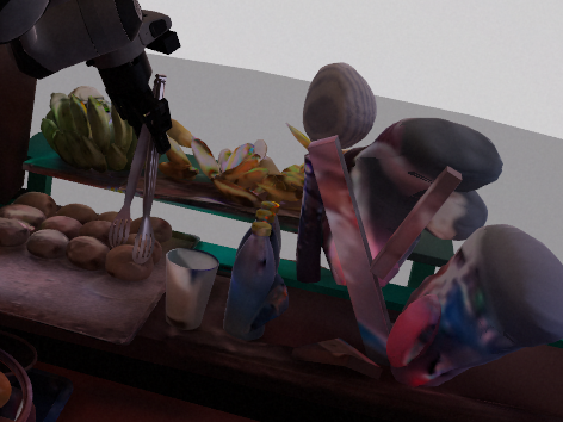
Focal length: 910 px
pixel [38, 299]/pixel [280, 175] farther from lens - Pixel [280, 175].
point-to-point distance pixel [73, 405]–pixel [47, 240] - 1.0 ft.
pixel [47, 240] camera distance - 4.7 ft.
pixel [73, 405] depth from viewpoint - 4.2 ft.
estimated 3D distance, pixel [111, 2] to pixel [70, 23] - 0.2 ft.
